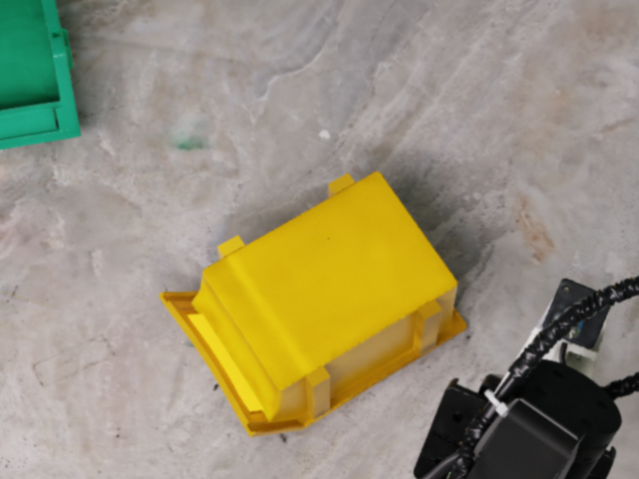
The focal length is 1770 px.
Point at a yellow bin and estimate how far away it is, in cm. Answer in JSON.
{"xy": [334, 265], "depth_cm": 119.1}
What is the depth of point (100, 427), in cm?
123.1
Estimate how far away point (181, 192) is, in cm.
129.8
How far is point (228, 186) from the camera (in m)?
1.300
